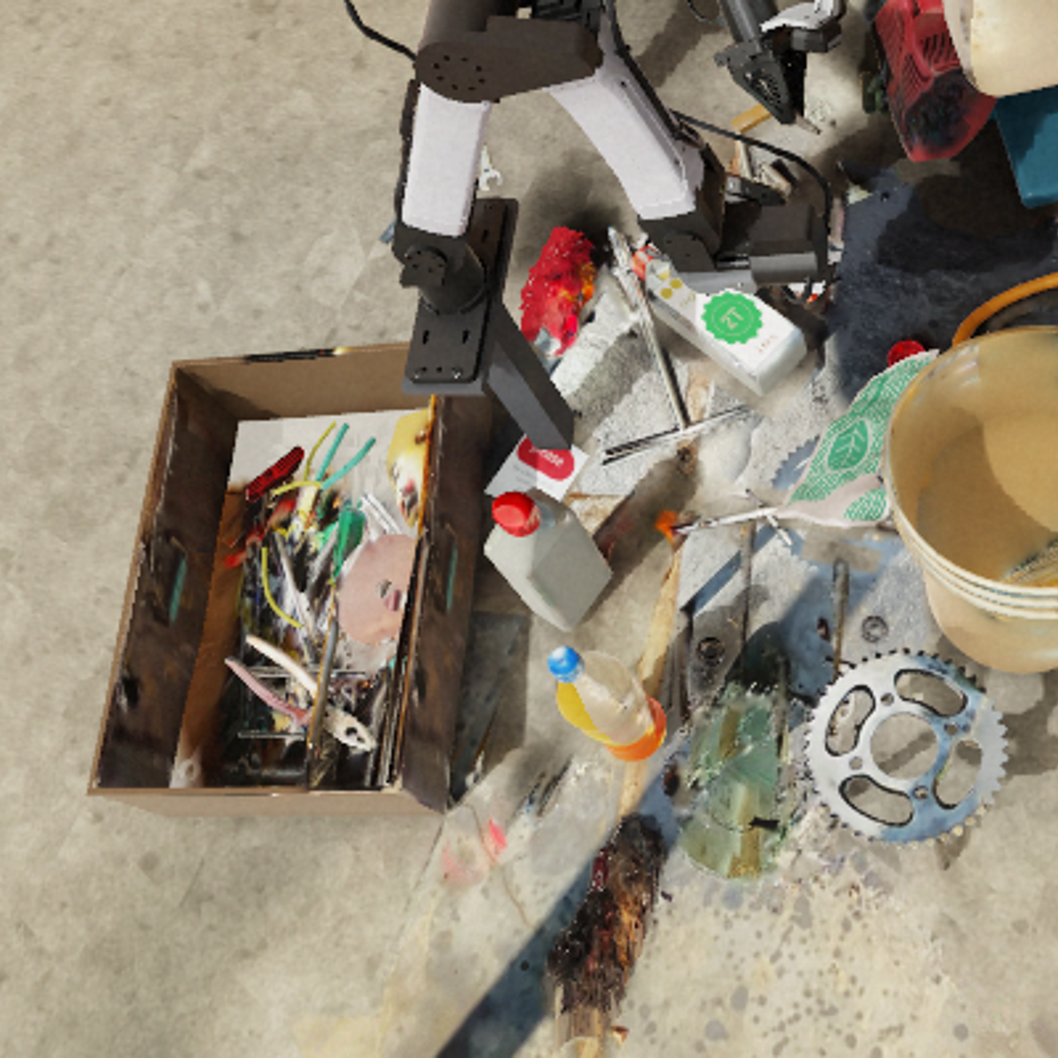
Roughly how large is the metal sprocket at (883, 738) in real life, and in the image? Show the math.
Real size ≈ 17.1 cm
Edges: (814, 703), (991, 792)
Size in pixels = √((991 − 814)² + (792 − 703)²) = 198 px
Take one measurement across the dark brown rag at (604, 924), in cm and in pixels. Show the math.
Real size ≈ 22.9 cm
Edges: (562, 1047), (641, 820)
Size in pixels = √((641 − 562)² + (1047 − 820)²) = 240 px
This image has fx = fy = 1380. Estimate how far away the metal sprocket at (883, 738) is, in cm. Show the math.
Distance from the camera = focal length × real size / size in pixels = 1380 × 17.1 / 198 = 119.2 cm
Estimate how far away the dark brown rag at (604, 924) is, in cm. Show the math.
Distance from the camera = focal length × real size / size in pixels = 1380 × 22.9 / 240 = 131.7 cm
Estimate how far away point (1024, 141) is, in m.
1.597
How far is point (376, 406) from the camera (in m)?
1.653
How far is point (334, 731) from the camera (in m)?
1.474
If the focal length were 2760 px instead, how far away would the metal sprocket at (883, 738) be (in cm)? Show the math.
Distance from the camera = focal length × real size / size in pixels = 2760 × 17.1 / 198 = 238.4 cm
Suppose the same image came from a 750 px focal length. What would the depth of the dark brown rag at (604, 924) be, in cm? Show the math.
Distance from the camera = focal length × real size / size in pixels = 750 × 22.9 / 240 = 71.6 cm
